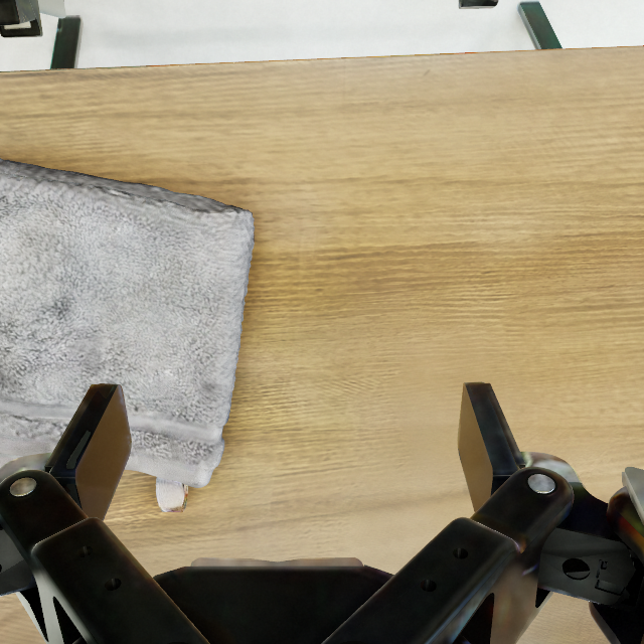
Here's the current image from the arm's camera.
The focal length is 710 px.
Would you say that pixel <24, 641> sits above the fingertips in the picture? no
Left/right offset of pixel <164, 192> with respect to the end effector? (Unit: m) 0.079 metres left
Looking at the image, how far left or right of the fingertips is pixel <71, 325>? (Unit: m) 0.131 metres left
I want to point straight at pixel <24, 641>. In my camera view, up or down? down
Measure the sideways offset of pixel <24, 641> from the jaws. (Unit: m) 0.199 metres left
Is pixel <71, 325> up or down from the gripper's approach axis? down
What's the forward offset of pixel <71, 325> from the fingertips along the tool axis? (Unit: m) about 0.187 metres
